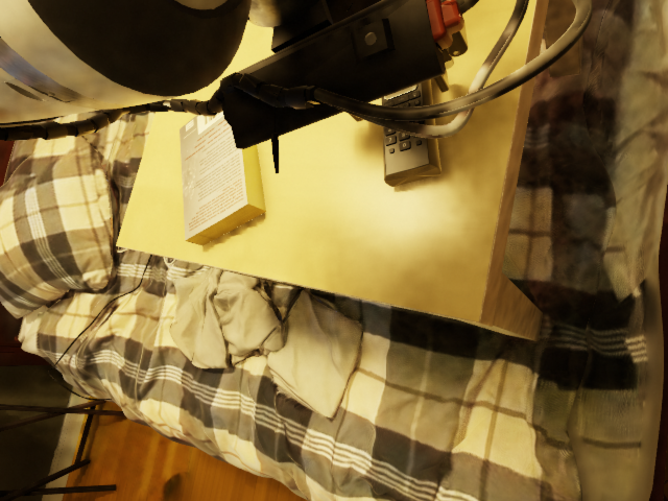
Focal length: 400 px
Would you say the spot at <551, 95> or the crumpled grey cloth at pixel <247, 320> is farther from the camera? Use a full sentence. Comparing the crumpled grey cloth at pixel <247, 320> and the spot at <551, 95>, the more distant object is the crumpled grey cloth at pixel <247, 320>.
Would you say the spot at <129, 329> or the spot at <594, 413> is farther from the camera? Use a full sentence. Comparing the spot at <594, 413> and the spot at <129, 329>, the more distant object is the spot at <129, 329>.
Would you say the spot at <201, 291> or the spot at <570, 447> is farther from the camera? Use a full sentence. Comparing the spot at <570, 447> and the spot at <201, 291>, the more distant object is the spot at <201, 291>.
The spot at <429, 201> is how far from the camera? Use a full sentence. The camera is separated from the spot at <429, 201> by 36.2 cm.
Where along the depth axis is the spot at <499, 3>, counting from the camera? Use a full sentence. From the viewpoint of this photo, the spot at <499, 3> is 37.0 cm away.
